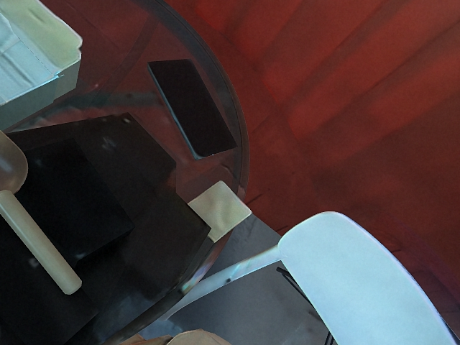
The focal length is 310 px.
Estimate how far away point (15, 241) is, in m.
0.25
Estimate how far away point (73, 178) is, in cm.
29.1
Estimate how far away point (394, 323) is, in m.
0.46
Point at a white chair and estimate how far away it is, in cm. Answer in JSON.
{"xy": [397, 308], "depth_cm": 44.9}
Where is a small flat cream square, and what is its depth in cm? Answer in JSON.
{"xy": [219, 212], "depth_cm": 40.4}
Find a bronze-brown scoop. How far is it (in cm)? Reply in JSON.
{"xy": [34, 240], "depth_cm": 23.2}
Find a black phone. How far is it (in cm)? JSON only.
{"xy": [215, 132], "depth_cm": 45.2}
